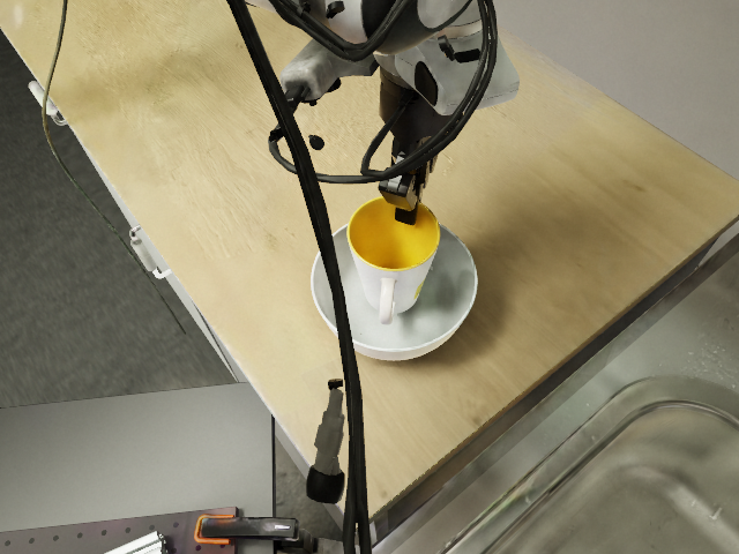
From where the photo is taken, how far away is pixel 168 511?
65.1 centimetres

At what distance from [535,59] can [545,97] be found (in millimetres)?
88

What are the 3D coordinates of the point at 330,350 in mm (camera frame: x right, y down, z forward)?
(-43, 82, 658)

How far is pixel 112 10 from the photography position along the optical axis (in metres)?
1.036

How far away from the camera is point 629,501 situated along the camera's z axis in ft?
2.306

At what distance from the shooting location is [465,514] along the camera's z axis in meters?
0.564

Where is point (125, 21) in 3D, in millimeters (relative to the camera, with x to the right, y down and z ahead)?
(-420, -440, 1017)

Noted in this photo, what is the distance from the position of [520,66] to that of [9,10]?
893 millimetres

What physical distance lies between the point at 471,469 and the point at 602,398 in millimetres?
160

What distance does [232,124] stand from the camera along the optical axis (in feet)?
2.840

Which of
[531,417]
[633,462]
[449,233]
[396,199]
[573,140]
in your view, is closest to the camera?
[396,199]

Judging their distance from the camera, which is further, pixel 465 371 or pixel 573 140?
pixel 573 140

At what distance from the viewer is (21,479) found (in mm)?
677

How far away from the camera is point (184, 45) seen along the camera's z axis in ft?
3.193

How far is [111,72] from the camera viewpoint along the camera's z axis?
0.943 meters

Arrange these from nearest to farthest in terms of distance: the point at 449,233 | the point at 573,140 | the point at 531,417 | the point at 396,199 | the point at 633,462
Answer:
the point at 396,199
the point at 531,417
the point at 449,233
the point at 633,462
the point at 573,140

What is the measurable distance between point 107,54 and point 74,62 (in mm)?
54

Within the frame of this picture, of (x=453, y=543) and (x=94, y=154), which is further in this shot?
(x=94, y=154)

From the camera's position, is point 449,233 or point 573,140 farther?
point 573,140

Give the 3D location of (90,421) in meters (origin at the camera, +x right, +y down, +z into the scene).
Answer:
(-0.335, 0.174, 0.711)

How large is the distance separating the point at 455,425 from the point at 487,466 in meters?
0.051

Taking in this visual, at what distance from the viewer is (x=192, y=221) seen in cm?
76.8

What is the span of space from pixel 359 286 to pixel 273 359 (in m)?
0.130
